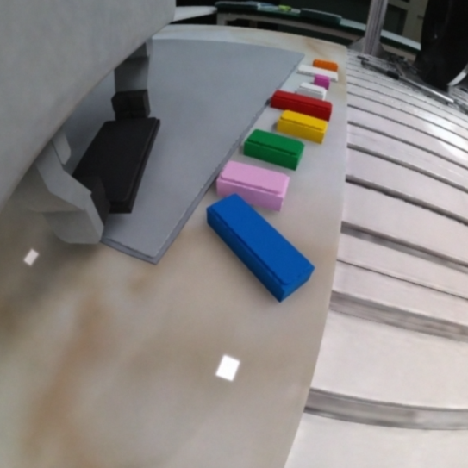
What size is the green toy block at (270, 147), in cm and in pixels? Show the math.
True size ≈ 3.3 cm
Opposite edges: (245, 140), (301, 157)
Size in the image = √((301 − 245)² + (157 − 140)²) = 59 px
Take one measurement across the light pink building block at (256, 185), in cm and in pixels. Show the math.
True size ≈ 3.2 cm
Opposite edges: (219, 175), (285, 193)
Size in the image = √((285 − 219)² + (193 − 175)²) = 68 px
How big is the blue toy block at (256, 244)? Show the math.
True size ≈ 4.8 cm
Opposite edges: (215, 202), (299, 287)
Size in the image = √((299 − 215)² + (287 − 202)²) = 120 px
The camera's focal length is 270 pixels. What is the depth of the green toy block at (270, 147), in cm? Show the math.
Depth = focal length × true size ÷ size in the image = 270 × 3.3 ÷ 59 = 15.1 cm
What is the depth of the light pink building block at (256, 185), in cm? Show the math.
Depth = focal length × true size ÷ size in the image = 270 × 3.2 ÷ 68 = 12.7 cm
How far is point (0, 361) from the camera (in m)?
0.068
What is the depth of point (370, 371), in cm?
7.7
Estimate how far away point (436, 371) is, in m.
0.073
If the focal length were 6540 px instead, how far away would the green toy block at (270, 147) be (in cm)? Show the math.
Depth = focal length × true size ÷ size in the image = 6540 × 3.3 ÷ 59 = 365.8 cm
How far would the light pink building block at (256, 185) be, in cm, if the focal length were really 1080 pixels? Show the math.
Depth = focal length × true size ÷ size in the image = 1080 × 3.2 ÷ 68 = 50.8 cm
